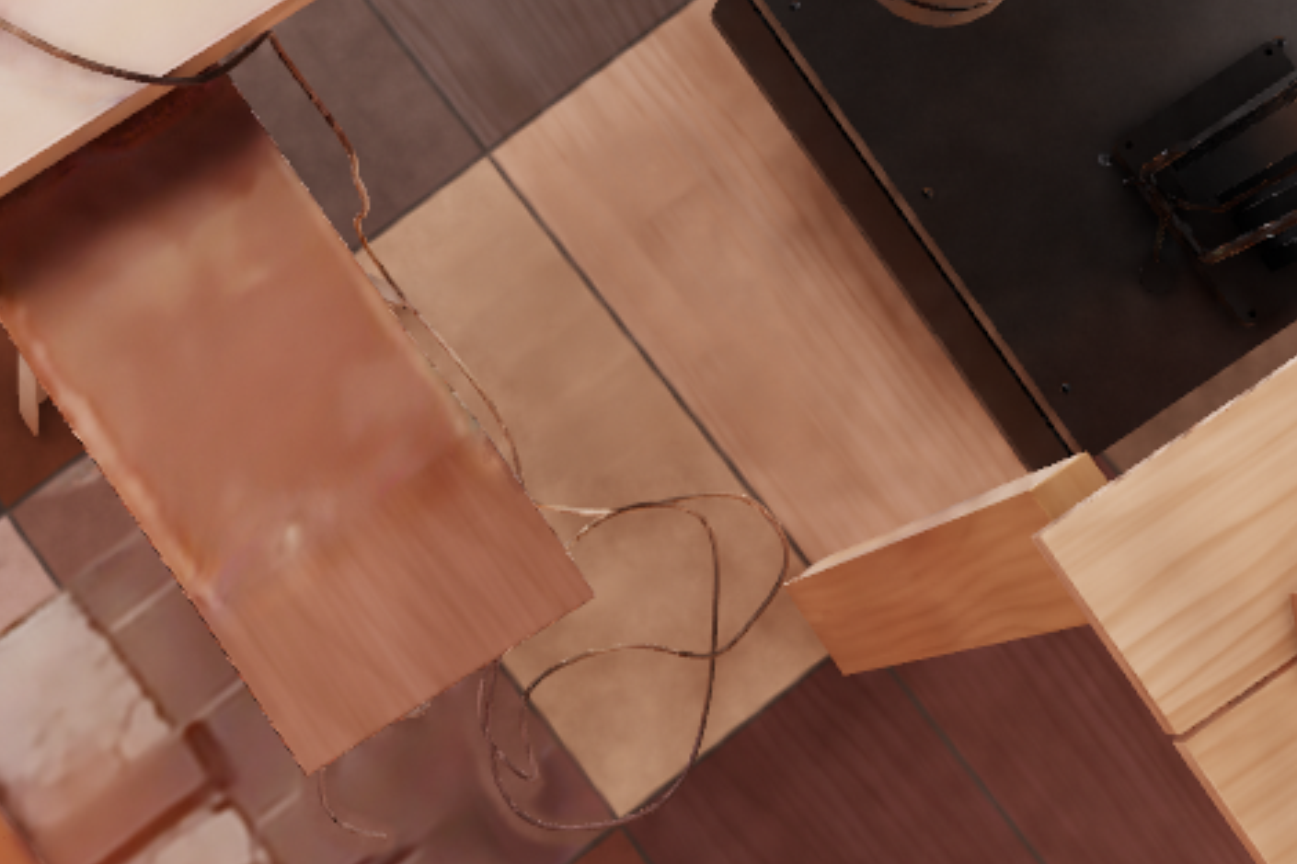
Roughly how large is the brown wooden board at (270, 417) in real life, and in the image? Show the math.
True size ≈ 41.9 cm
Opposite edges: (84, 143), (452, 686)
Apparent size = √((452 - 84)² + (686 - 143)²) = 656 px
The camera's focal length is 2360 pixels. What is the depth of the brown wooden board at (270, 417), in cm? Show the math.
Distance from the camera = focal length × true size / apparent size = 2360 × 41.9 / 656 = 150.7 cm
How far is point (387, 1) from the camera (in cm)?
247.4
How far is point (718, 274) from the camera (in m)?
2.416
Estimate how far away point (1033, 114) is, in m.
2.023
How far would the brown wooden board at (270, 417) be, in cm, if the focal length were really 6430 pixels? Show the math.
Distance from the camera = focal length × true size / apparent size = 6430 × 41.9 / 656 = 410.7 cm
